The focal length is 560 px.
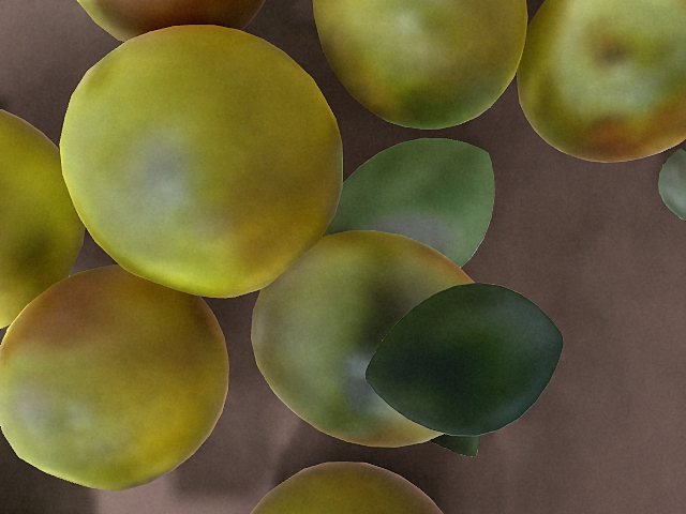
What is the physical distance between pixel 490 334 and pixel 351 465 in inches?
1.45

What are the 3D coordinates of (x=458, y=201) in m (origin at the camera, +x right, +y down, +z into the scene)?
(0.022, -0.011, 0.107)

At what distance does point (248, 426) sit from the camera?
0.108 metres

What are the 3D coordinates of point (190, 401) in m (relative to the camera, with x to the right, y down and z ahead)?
(-0.022, 0.021, 0.080)

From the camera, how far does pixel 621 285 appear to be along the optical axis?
110 millimetres

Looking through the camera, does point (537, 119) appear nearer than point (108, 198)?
No

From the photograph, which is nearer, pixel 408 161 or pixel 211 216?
pixel 211 216

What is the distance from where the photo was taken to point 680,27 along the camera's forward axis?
0.077 m

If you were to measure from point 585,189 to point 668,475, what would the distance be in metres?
0.059

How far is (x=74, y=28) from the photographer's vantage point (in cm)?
10.7

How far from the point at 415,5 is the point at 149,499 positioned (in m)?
0.099

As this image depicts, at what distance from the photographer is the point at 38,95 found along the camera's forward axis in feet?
0.351

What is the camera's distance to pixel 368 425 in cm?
7.6

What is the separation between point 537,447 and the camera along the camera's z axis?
110 mm

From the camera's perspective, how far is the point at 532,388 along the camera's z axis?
0.068m

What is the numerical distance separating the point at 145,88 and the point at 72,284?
0.032m

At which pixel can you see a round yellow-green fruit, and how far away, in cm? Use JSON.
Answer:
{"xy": [112, 337], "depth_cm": 7.5}
